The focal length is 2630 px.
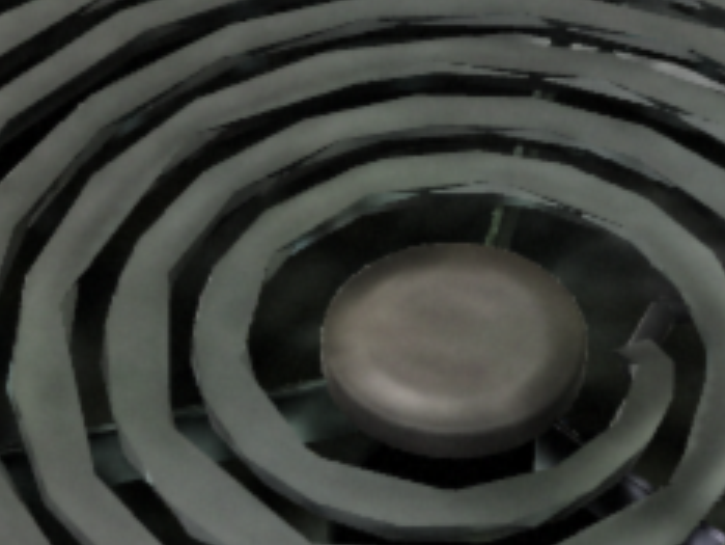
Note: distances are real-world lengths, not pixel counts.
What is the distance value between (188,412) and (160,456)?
0.045ft

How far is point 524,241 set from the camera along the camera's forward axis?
1.382ft

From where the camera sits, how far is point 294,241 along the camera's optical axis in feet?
1.20

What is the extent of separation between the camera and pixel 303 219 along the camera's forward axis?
14.52 inches

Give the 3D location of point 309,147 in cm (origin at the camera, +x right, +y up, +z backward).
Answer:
(-0.8, 1.8, -37.9)

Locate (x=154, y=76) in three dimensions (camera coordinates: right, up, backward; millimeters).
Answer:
(-31, 29, -391)

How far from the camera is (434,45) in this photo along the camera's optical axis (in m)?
0.40

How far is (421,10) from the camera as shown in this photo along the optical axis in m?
0.40

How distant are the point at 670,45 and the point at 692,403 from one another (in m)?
0.05

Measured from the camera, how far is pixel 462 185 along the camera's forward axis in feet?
1.23

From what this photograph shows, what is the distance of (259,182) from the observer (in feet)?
1.23

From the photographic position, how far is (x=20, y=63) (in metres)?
0.41

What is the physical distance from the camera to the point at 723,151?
16.76 inches

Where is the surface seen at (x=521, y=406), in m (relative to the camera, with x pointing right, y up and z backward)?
(0.021, -0.018, -0.345)
